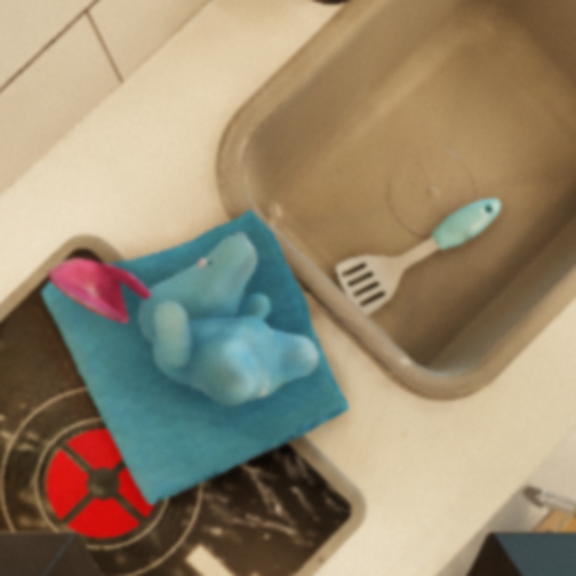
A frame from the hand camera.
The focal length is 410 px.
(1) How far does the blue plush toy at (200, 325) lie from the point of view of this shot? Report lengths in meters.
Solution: 0.161
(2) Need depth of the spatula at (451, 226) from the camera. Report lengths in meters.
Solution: 0.282
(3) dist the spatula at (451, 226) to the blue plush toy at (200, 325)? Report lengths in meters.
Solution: 0.192
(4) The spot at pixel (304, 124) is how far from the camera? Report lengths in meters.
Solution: 0.261
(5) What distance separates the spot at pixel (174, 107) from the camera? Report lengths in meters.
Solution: 0.234
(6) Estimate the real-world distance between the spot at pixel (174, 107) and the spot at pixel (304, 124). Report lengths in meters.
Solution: 0.069
